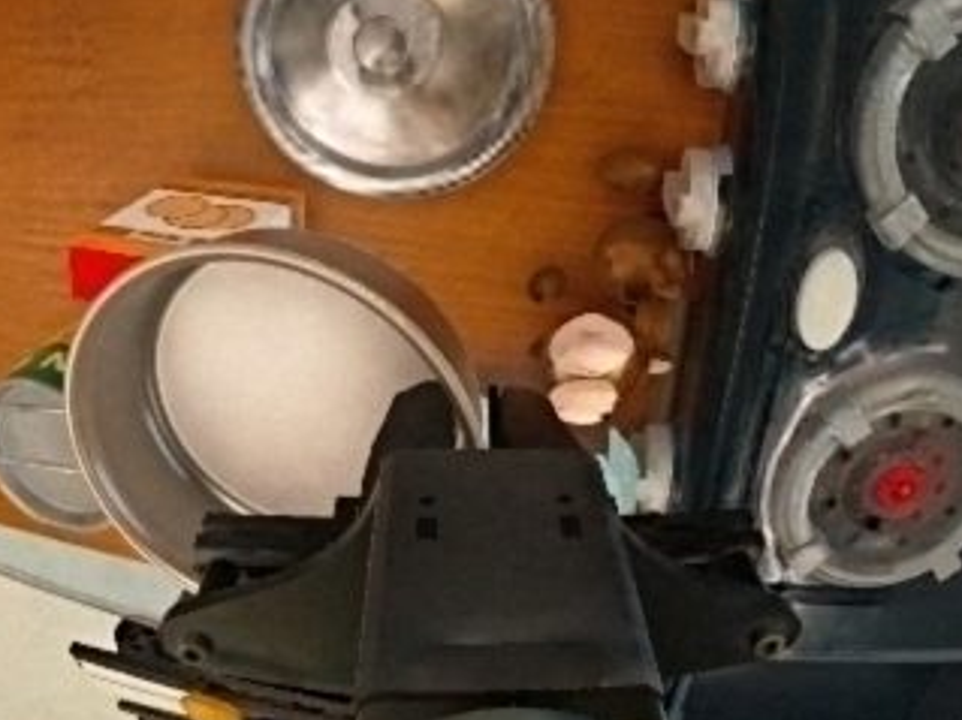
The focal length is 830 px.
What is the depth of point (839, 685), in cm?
30.9
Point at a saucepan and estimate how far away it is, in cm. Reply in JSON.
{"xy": [254, 350], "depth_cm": 19.1}
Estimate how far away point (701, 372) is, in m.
0.239
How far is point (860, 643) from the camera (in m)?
0.257
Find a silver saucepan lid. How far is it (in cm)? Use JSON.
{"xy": [357, 7], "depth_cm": 24.0}
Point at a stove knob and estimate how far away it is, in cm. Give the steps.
Position in the image: (680, 206)
Endpoints: (689, 148), (689, 250)
Apparent span = 250 − 148 = 102 px
Actual span ≈ 2.9 cm
Depth = focal length × actual span / apparent span = 830 × 2.9 / 102 = 23.6 cm
